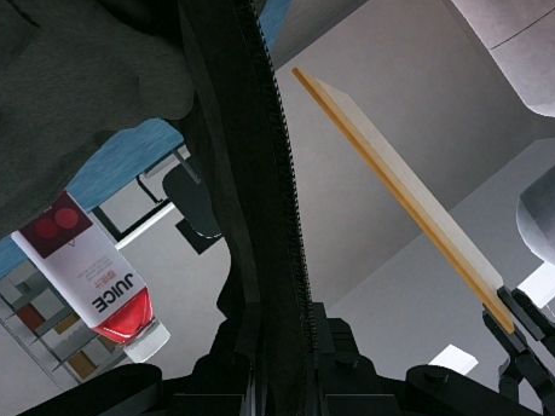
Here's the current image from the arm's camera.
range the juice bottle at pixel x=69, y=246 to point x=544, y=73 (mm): 442
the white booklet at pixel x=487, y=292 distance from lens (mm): 310
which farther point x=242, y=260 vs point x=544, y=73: point x=544, y=73
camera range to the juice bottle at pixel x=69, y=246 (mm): 451
